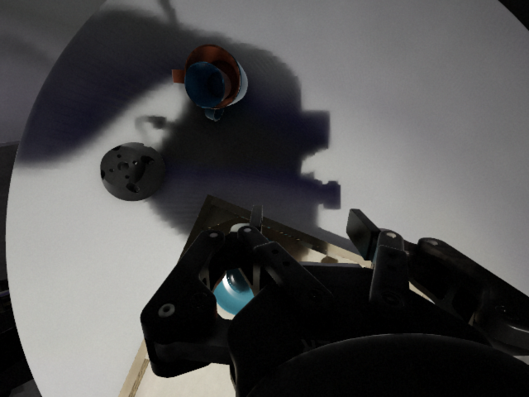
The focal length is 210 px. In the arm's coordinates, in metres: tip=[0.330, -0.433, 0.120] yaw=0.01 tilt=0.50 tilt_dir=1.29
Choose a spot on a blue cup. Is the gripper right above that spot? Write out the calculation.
Blue cup: at (211, 86)
Spot straight below the gripper: (276, 215)
Gap right in the picture ≈ -0.092 m
Gap up in the picture ≈ 0.152 m
Picture right, in the arm's axes = (cos(yaw), sin(yaw)) = (cos(0.01), sin(0.01)) = (1.000, 0.010)
Picture up, in the arm's axes = (-sin(yaw), cos(yaw)) = (-0.010, 1.000)
Move = gap right · picture right + gap up · picture up = -0.092 · (1.000, 0.010) + 0.152 · (-0.010, 1.000) = (-0.094, 0.151) m
Target = tip + move = (0.330, -0.433) + (-0.094, 0.151) = (0.236, -0.282) m
Length of the move = √((-0.094)² + 0.151²) = 0.178 m
Lined up (within 0.02 m)? 0.178 ≥ 0.02, so no
